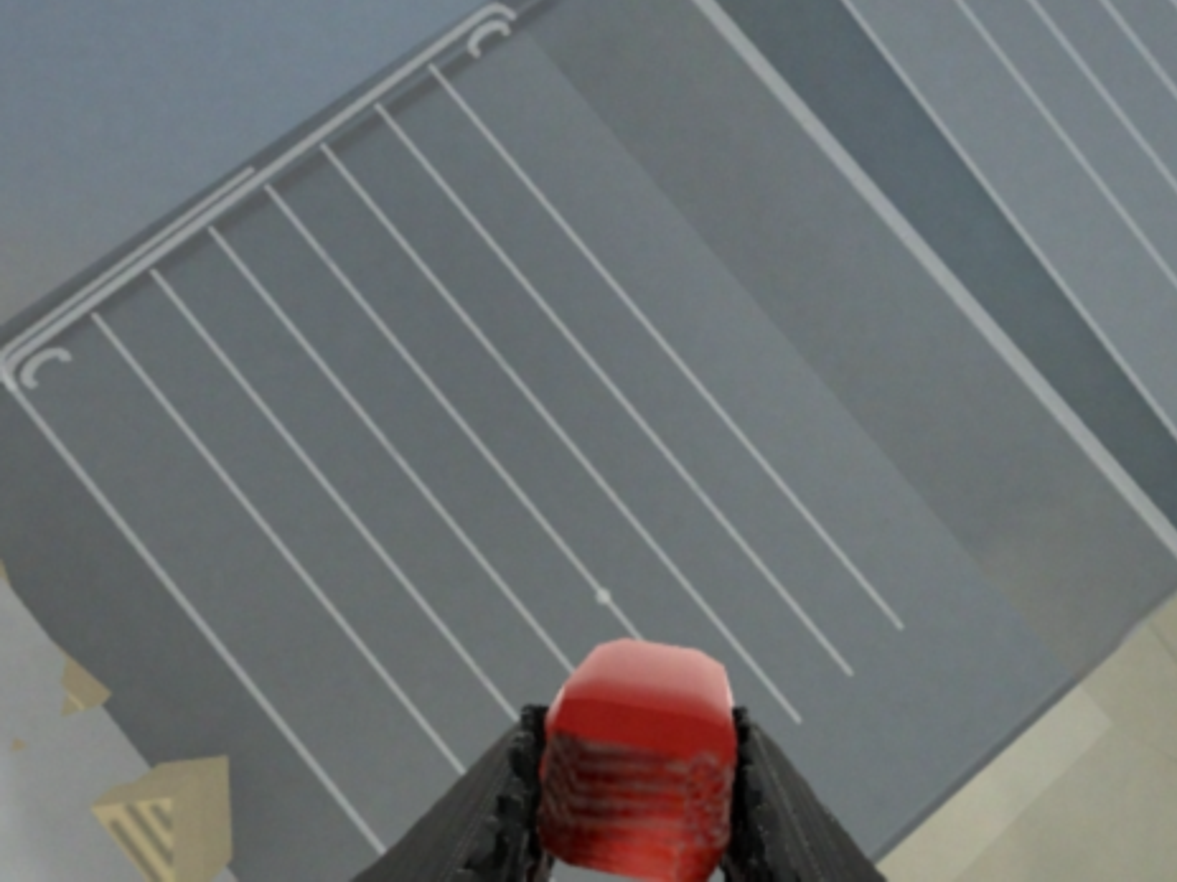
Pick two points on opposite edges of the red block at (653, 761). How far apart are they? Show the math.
Real size ≈ 2.2 cm
Endpoints: (547, 751), (734, 769)
Size in the image = √((734 − 547)² + (769 − 751)²) = 188 px
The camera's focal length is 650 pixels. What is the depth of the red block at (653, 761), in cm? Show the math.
Depth = focal length × real size / size in the image = 650 × 2.2 / 188 = 7.6 cm
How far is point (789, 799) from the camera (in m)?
0.064
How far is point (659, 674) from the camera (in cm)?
8.4
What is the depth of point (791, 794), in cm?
6.5
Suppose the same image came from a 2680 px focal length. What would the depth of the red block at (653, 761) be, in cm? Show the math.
Depth = focal length × real size / size in the image = 2680 × 2.2 / 188 = 31.4 cm
